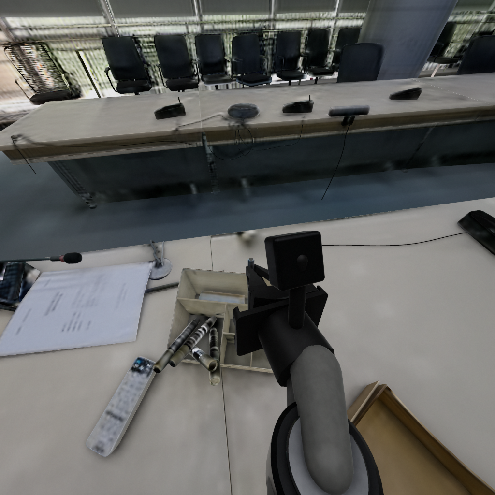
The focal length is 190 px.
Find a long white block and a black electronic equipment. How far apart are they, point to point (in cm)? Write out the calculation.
Long white block: pixel (110, 420), depth: about 32.6 cm
Black electronic equipment: pixel (299, 107), depth: about 131.6 cm
Offset in the image plane: about 141.0 cm
Depth offset = 131.6 - 32.6 = 99.0 cm
Straight-line distance = sqrt(offset in the image plane^2 + depth offset^2) = sqrt(141.0^2 + 99.0^2) = 172.3 cm
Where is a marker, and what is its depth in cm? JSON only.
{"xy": [214, 338], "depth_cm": 38.9}
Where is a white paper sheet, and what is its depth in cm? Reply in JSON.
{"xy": [95, 320], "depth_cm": 44.6}
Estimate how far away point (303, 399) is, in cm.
11.9
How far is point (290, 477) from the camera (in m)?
0.096
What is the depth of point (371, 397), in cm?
32.2
